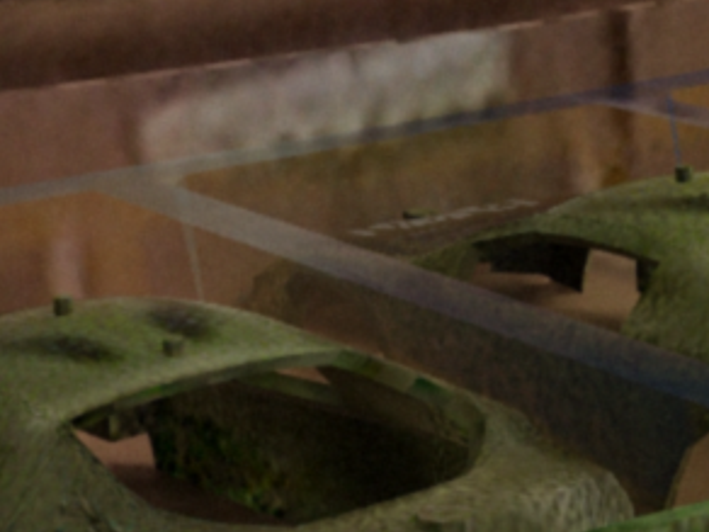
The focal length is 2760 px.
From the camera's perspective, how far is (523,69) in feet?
1.27

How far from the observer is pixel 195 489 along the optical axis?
0.994 ft

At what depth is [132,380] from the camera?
252mm

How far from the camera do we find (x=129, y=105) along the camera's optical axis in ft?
1.17

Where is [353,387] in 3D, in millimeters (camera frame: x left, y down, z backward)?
(0, 12, -270)

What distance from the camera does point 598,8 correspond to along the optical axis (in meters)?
0.41

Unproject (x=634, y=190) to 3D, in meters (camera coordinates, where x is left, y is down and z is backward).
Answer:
(-0.032, -0.009, -0.317)

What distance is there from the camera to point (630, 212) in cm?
30.8

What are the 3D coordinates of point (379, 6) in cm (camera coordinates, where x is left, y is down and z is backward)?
(-0.4, -3.6, -38.6)

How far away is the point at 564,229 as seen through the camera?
31.1 cm

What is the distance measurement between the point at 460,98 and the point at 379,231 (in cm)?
3.8

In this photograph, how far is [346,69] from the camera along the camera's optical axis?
0.37 meters

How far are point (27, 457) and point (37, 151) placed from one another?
0.368 ft

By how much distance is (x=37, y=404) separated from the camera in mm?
249

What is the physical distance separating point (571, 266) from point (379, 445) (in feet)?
0.34
